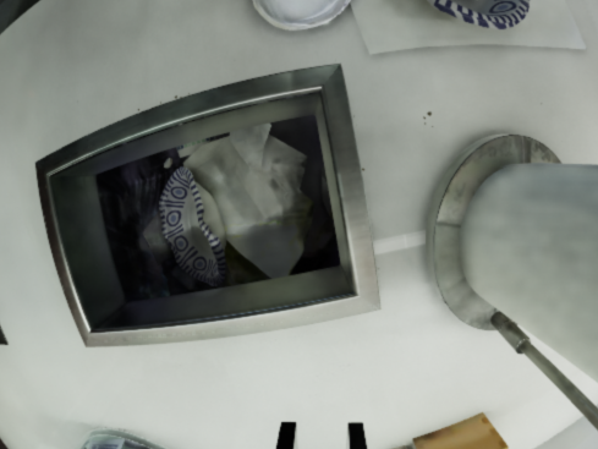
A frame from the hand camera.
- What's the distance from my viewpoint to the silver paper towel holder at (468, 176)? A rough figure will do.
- ~18 cm.
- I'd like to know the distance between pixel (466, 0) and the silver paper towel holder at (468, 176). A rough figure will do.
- ~16 cm.
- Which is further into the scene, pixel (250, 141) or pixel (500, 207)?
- Pixel (250, 141).
